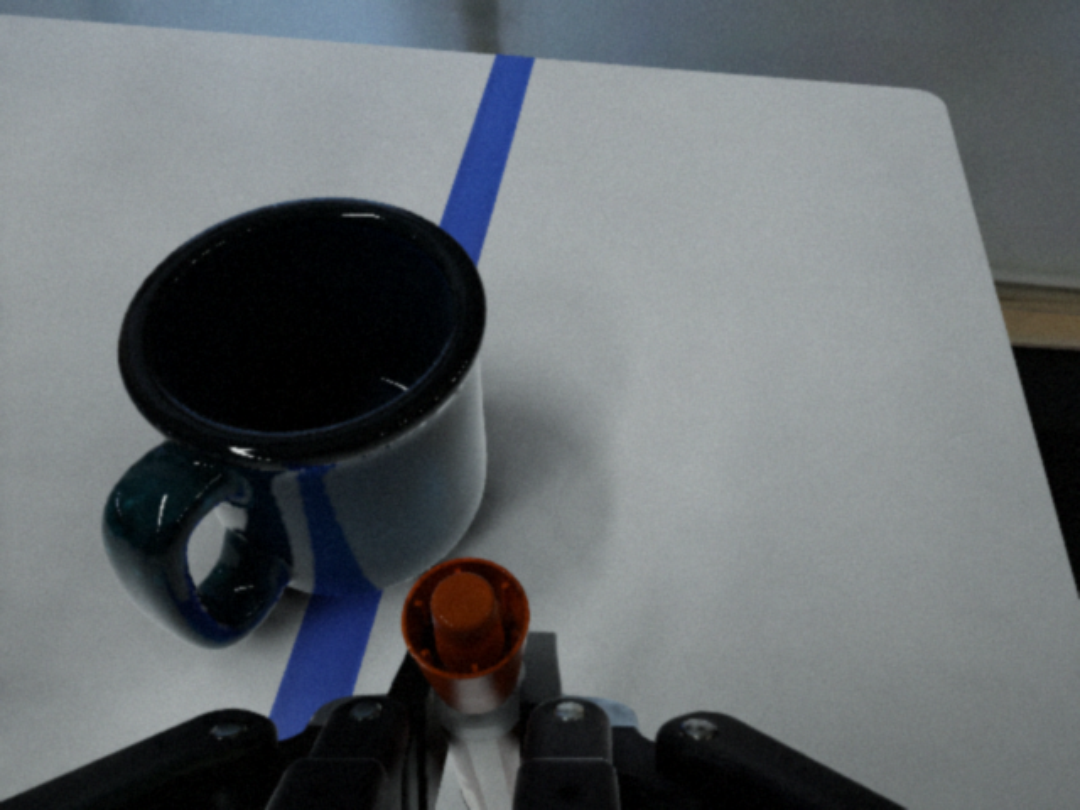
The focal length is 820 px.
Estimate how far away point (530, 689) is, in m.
0.136
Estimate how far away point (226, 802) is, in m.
0.110
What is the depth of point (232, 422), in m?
0.288
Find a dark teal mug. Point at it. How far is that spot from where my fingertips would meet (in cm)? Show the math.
Where the fingertips would meet: pixel (487, 679), depth ≈ 16.7 cm
Dark teal mug: pixel (331, 491), depth ≈ 22.4 cm
Forward = object depth - fingertip depth = 22.4 - 16.7 = 5.7 cm
Right of the fingertips ≈ -4.6 cm
Down from the fingertips ≈ -3.2 cm
Straight-line distance = sqrt(forward^2 + right^2 + down^2) = sqrt(5.7^2 + (-4.6)^2 + (-3.2)^2) = 8.0 cm
